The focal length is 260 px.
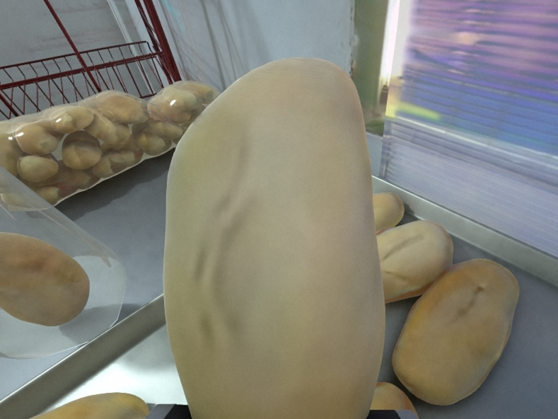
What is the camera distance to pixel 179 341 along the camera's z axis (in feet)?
0.206

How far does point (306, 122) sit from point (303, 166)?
0.012 metres

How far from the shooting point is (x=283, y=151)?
6.4 cm

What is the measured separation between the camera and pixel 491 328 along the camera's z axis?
0.191 metres

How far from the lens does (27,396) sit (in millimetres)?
232

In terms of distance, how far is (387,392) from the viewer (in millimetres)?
183

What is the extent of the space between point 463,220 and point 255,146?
1.036 ft

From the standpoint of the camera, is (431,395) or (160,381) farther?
(160,381)

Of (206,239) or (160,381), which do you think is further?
(160,381)

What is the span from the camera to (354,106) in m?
0.079

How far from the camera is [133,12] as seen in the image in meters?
1.065

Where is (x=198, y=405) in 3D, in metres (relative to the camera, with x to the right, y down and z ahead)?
(-0.019, 0.046, 0.062)

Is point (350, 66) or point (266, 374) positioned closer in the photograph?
point (266, 374)

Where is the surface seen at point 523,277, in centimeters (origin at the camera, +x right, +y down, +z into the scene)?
(24.6, 6.8, 25.1)

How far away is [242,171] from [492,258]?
1.060 ft

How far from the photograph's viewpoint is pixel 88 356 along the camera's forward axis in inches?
9.86

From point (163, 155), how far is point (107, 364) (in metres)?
0.430
